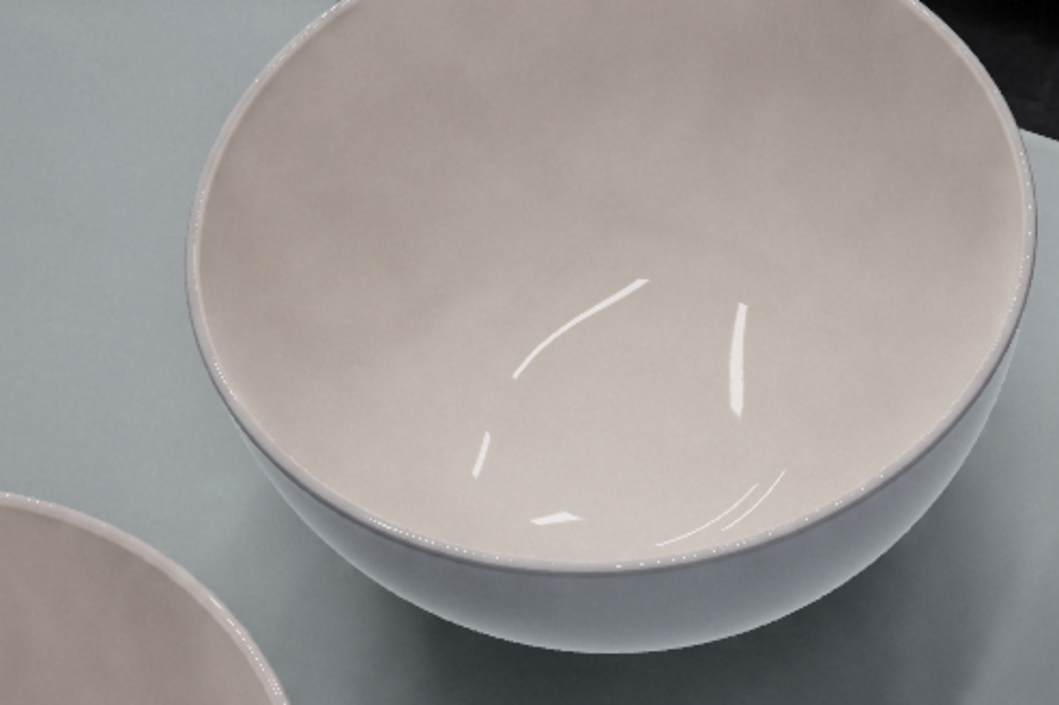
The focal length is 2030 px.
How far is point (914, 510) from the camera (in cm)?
27.5
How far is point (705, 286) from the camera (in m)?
0.342
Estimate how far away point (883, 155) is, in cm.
32.4
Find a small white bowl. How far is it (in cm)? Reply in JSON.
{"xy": [527, 424], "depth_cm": 33.1}
